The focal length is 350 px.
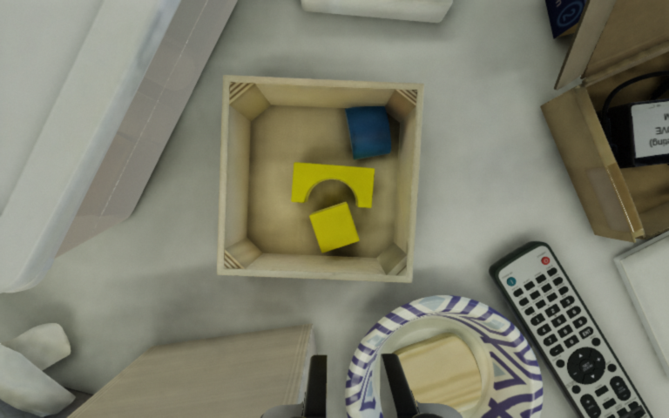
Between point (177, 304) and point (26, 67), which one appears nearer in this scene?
point (26, 67)

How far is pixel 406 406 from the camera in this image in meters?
0.10

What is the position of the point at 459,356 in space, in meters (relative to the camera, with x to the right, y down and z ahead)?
(0.103, 0.122, 0.291)

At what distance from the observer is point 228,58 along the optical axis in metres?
0.29

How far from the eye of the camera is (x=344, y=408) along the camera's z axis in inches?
12.03

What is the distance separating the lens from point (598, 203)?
0.27m

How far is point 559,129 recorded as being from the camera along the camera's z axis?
279 millimetres

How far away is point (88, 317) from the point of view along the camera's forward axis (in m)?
0.30

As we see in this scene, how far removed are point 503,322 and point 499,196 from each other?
0.10 m

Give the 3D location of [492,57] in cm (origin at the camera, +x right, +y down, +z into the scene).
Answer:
(13.0, -12.5, 29.0)

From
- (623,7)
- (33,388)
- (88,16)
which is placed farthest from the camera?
(33,388)

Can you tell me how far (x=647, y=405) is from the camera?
306 millimetres

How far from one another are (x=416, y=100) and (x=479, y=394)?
242 mm

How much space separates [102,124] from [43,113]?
3.3 cm

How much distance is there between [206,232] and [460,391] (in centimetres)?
25.0

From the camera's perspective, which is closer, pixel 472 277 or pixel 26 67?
pixel 26 67

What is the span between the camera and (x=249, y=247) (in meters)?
0.28
